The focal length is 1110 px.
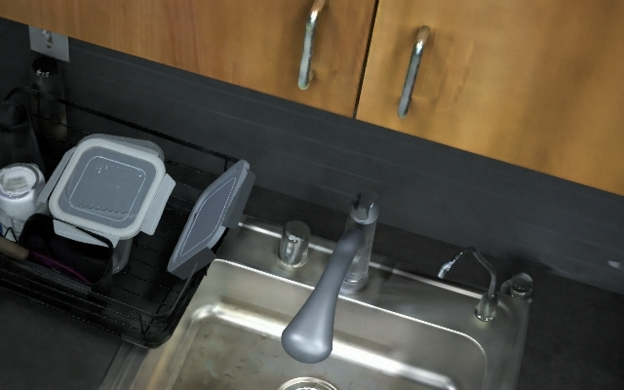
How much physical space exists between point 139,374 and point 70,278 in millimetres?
176

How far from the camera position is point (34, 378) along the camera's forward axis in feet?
4.996

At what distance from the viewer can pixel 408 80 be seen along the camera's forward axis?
3.593ft

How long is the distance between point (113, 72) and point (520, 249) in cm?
68.7

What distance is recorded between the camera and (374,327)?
170.1 cm

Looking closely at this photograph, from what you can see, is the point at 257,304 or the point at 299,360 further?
the point at 257,304

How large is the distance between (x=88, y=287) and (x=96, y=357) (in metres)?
0.129

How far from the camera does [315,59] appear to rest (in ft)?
3.800

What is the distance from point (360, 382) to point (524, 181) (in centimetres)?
40.5

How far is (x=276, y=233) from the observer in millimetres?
1730

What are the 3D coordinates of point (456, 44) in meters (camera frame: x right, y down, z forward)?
(0.143, -0.148, 1.089)

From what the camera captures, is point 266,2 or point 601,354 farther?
point 601,354

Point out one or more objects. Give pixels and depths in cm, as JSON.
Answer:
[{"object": "gray translucent container lid", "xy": [202, 234], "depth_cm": 155.0}, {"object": "clear food container", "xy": [116, 137], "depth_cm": 157.5}, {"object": "tap spout", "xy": [316, 312], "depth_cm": 140.2}, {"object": "shiny rounded container", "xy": [51, 77], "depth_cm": 169.0}, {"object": "black wire dish rack", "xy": [159, 316], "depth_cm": 146.1}]

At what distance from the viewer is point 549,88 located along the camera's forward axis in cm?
109.5

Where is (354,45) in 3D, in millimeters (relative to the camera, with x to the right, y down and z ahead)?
(43, -153, 1129)

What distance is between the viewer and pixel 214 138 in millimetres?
1743

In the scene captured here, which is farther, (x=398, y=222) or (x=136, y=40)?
(x=398, y=222)

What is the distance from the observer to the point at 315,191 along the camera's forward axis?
176.5 cm
